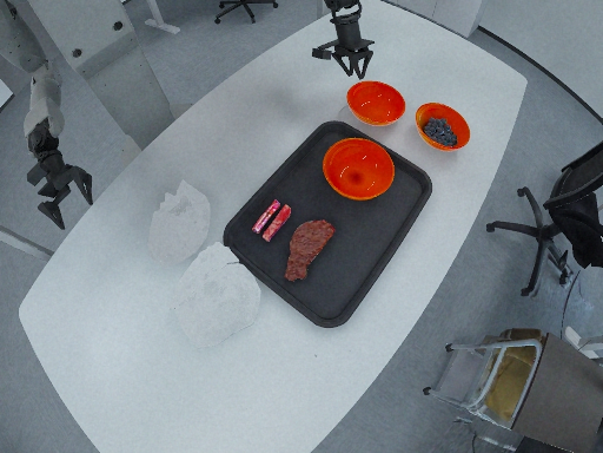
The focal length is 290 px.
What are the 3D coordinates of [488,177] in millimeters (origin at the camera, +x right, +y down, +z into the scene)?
(489, -128, 651)

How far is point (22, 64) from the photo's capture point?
0.490 metres

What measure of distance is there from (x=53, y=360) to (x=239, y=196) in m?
0.664

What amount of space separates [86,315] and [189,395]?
1.065ft

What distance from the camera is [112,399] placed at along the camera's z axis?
1.574 feet

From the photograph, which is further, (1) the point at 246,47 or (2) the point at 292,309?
(1) the point at 246,47

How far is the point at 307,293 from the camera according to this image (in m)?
0.562

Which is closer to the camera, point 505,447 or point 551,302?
point 505,447

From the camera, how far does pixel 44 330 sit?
0.532 m

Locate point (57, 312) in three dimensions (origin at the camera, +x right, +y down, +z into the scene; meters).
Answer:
(-0.638, 0.223, 0.552)

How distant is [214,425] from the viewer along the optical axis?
0.469 m

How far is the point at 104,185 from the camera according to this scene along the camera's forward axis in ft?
5.296

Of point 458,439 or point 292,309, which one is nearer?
point 292,309

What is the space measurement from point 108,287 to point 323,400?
1.765ft

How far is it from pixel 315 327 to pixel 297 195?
28.4cm

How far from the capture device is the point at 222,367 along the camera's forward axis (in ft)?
1.687

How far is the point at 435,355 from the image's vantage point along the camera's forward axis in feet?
3.937
